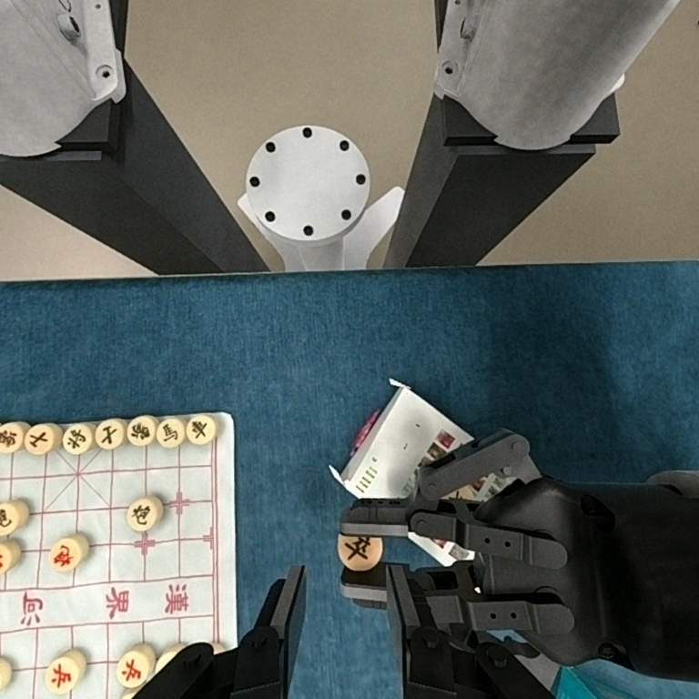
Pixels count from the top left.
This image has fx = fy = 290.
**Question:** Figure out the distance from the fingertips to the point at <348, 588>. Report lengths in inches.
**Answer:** 1.2

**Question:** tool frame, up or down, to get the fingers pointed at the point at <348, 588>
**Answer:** down

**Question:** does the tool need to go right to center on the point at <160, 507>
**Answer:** No.

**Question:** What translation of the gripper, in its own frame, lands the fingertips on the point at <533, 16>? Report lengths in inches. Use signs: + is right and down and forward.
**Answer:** +5.3, -14.1, +1.6

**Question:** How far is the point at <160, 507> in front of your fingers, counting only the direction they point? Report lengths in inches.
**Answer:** 4.7

